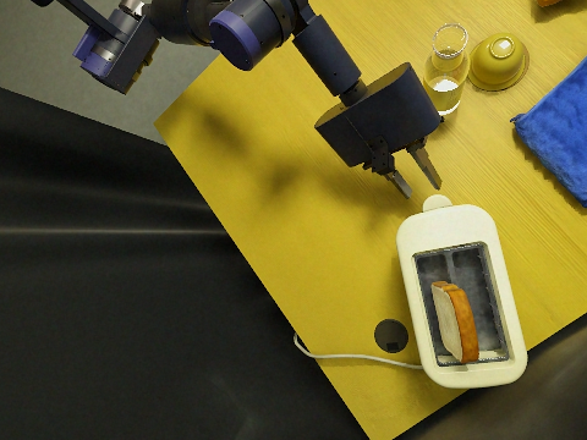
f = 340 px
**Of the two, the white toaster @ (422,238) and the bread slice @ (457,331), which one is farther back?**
The white toaster, I'd say.

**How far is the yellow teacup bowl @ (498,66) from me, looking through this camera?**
The depth is 48.6 cm.

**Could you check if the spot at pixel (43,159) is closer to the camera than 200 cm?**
yes

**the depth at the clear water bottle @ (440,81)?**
Its depth is about 44.6 cm.

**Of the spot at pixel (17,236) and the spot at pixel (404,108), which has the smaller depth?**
The spot at pixel (404,108) is nearer.

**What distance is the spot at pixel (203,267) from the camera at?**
It's roughly 109.9 cm from the lens.

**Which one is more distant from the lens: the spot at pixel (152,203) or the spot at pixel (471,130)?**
Looks like the spot at pixel (152,203).

